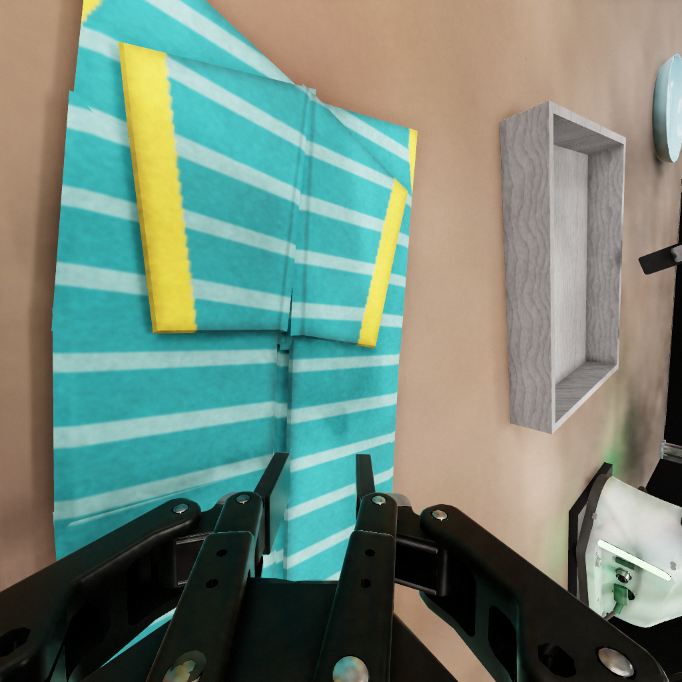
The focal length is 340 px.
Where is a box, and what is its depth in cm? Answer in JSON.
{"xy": [582, 246], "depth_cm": 42.9}
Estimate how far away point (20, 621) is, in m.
0.066
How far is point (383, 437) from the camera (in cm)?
21.6
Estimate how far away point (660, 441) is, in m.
0.949
